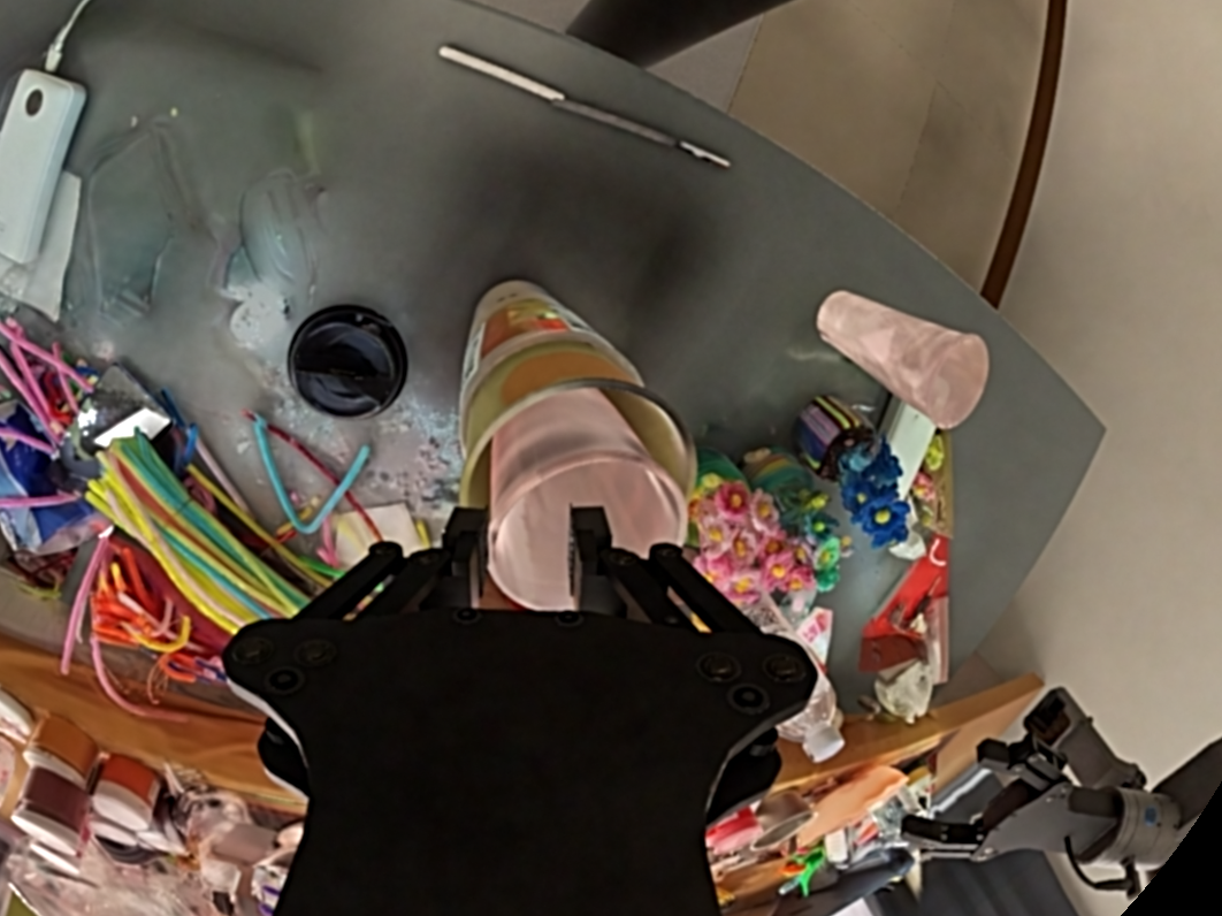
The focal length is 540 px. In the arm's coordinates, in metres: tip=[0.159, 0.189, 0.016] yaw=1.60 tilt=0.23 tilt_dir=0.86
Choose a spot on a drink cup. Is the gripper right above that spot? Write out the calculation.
Drink cup: at (503, 325)
Where the gripper would land: (520, 493)
Error right in the picture ≈ 0.007 m (as if seen from straight overhead; perspective puts the point's pixel left of the landing spot)
Error up in the picture ≈ 0.020 m
Picture right, in the arm's axes = (cos(yaw), sin(yaw)) = (cos(1.60), sin(1.60)) = (-0.029, 1.000)
Picture up, in the arm's axes = (-sin(yaw), cos(yaw)) = (-1.000, -0.029)
Move = error right × picture right + error up × picture up = 0.007 × (-0.029, 1.000) + 0.020 × (-1.000, -0.029) = (-0.020, 0.006) m
Target = tip + move = (0.159, 0.189) + (-0.020, 0.006) = (0.139, 0.195) m
Distance to move = √((-0.020)² + 0.006²) = 0.021 m
Lined up (within 0.02 m)? 0.021 ≥ 0.02, so no
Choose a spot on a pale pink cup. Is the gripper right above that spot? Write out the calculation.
Pale pink cup: at (908, 365)
Where the gripper would land: (520, 493)
Error right in the picture ≈ 0.288 m
Error up in the picture ≈ -0.019 m (as if seen from straight overhead; perspective puts the point's pixel above the landing spot)
Picture right, in the arm's axes = (cos(yaw), sin(yaw)) = (cos(1.60), sin(1.60)) = (-0.029, 1.000)
Picture up, in the arm's axes = (-sin(yaw), cos(yaw)) = (-1.000, -0.029)
Move = error right × picture right + error up × picture up = 0.288 × (-0.029, 1.000) + (-0.019) × (-1.000, -0.029) = (0.011, 0.289) m
Target = tip + move = (0.159, 0.189) + (0.011, 0.289) = (0.170, 0.478) m
Distance to move = √(0.011² + 0.289²) = 0.289 m
Lined up (within 0.02 m)? 0.289 ≥ 0.02, so no
